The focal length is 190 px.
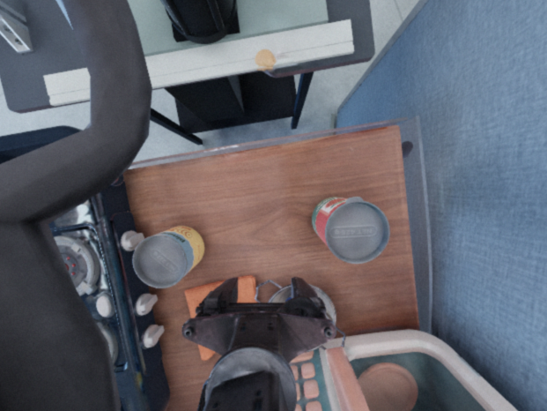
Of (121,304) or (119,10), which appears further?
(121,304)

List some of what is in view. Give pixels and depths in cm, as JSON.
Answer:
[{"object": "tomato can", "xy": [357, 234], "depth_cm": 20.0}]

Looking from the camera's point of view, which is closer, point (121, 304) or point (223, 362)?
point (223, 362)

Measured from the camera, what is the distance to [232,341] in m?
0.104

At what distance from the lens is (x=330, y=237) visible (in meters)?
0.201

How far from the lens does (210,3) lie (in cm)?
20.0

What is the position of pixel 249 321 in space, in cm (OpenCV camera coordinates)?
(-1.4, 7.2, 12.0)

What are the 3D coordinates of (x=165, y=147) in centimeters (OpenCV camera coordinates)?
(-53.3, -28.8, 94.5)

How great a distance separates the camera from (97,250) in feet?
0.805

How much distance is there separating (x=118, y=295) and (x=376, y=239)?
0.320 meters

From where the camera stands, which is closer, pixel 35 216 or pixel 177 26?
pixel 35 216

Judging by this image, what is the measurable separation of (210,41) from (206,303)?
0.307m

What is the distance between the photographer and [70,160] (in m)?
0.016

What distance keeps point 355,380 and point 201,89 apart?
2.175ft

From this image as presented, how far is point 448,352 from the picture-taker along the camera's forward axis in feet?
0.791

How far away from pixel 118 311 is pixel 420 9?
0.732 m

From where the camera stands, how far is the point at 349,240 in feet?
0.660

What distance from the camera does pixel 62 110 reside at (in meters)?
0.942
